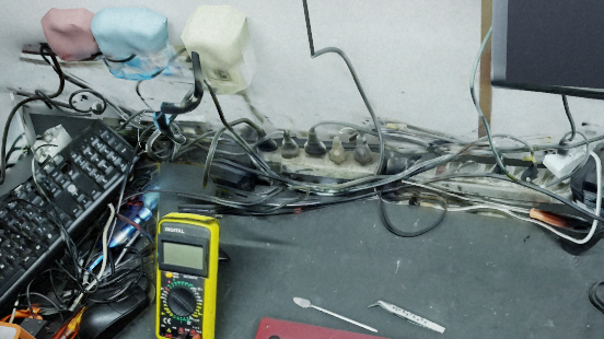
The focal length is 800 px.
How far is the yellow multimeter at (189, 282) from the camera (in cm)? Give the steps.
Real span ≈ 9.1 cm
Edges: (156, 282), (216, 283)
Span in pixels = sqrt((216 - 156)^2 + (283 - 282)^2) = 60 px
Depth = focal length * real span / span in pixels = 800 * 9.1 / 60 = 121.3 cm
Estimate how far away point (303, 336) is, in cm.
119.0
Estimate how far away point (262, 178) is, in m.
1.342
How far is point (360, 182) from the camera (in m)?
1.297
